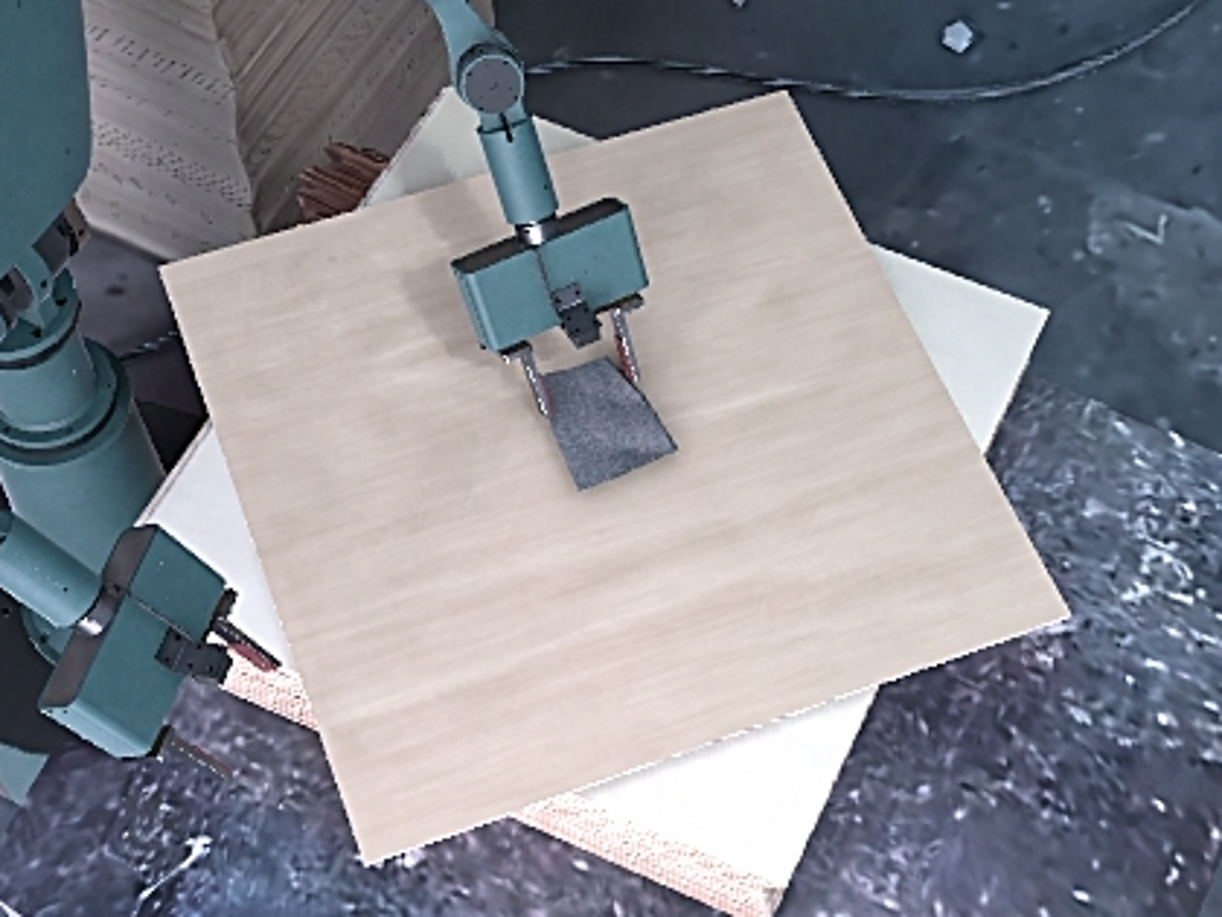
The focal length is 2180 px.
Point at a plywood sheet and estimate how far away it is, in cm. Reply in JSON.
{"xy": [746, 787], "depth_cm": 174.1}
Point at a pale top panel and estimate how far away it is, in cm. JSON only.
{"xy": [440, 574], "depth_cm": 182.0}
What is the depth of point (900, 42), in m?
3.38
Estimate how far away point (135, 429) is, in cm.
224.6
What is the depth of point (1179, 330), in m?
3.13
